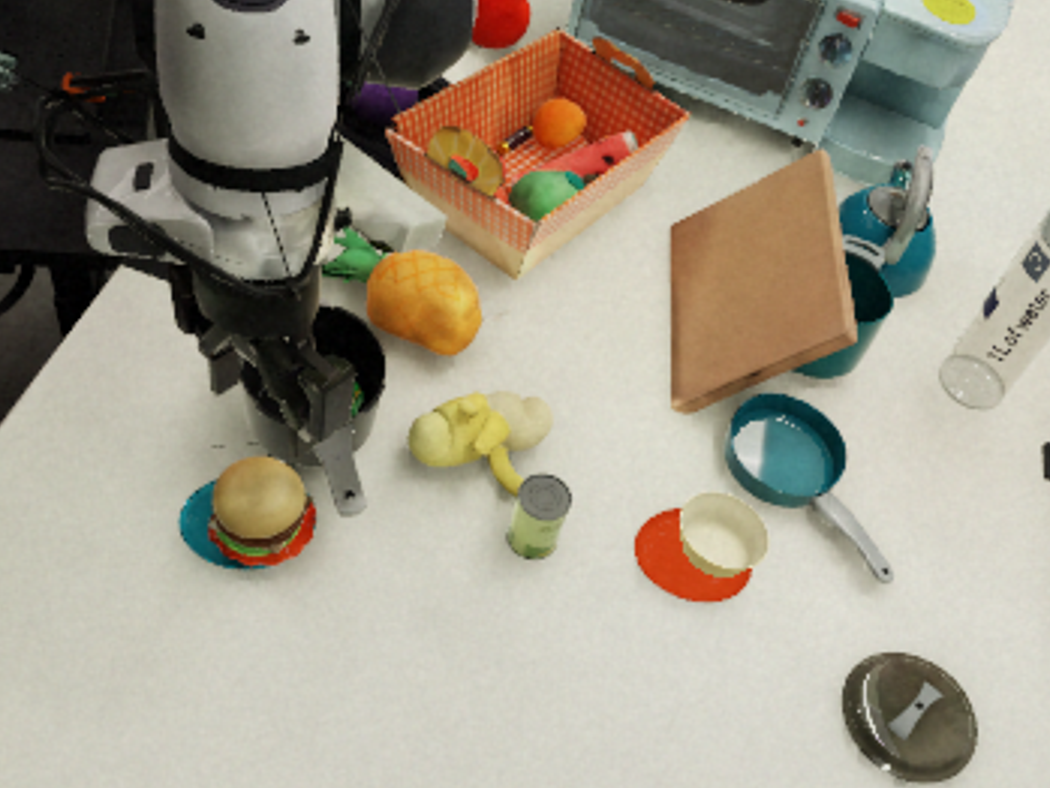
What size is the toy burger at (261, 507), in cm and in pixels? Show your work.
Real size ≈ 8.2 cm
Edges: (261, 457), (261, 565)
Size in pixels = 565 - 457 = 108 px
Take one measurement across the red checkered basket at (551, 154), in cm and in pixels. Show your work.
Real size ≈ 18.8 cm
Edges: (485, 66), (599, 219)
Size in pixels = √((599 - 485)² + (219 - 66)²) = 191 px
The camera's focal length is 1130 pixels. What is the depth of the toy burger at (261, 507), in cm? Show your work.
Distance from the camera = focal length · real size / size in pixels = 1130 · 8.2 / 108 = 85.8 cm
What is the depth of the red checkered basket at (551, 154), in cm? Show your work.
Distance from the camera = focal length · real size / size in pixels = 1130 · 18.8 / 191 = 111.2 cm
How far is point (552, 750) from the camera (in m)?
0.84
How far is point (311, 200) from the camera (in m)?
0.60
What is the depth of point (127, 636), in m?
0.82
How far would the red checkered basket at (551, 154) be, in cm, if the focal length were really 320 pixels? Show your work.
Distance from the camera = focal length · real size / size in pixels = 320 · 18.8 / 191 = 31.5 cm
